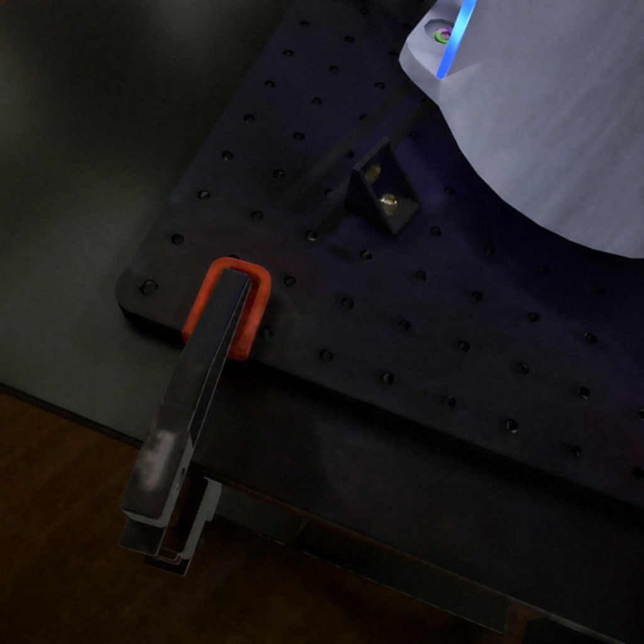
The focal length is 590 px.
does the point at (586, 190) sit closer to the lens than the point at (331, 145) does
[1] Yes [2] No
1
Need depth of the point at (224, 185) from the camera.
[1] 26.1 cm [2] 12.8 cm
1
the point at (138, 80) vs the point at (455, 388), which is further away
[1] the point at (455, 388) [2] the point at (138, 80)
2
